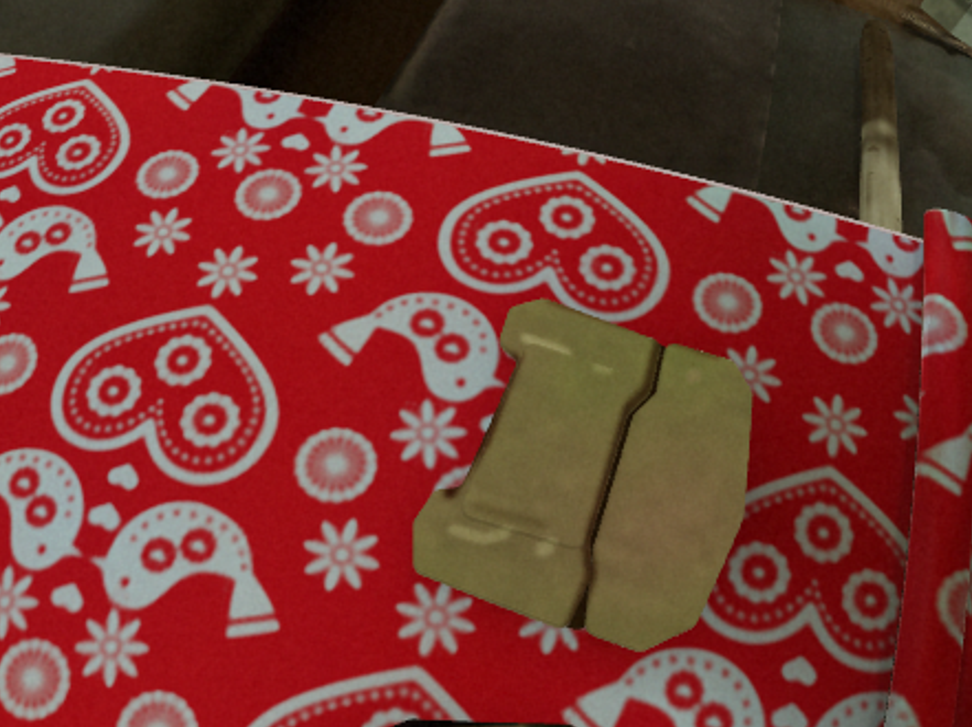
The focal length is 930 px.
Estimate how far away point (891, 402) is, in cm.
22.7
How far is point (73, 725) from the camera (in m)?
0.19
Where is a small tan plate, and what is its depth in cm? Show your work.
Location: (633, 558)
Endpoints: (485, 433), (738, 530)
Apparent span = √((738 - 485)² + (530 - 433)²) = 271 px
Real span ≈ 6.4 cm
Distance = focal length × real span / apparent span = 930 × 6.4 / 271 = 22.0 cm
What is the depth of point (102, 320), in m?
0.25
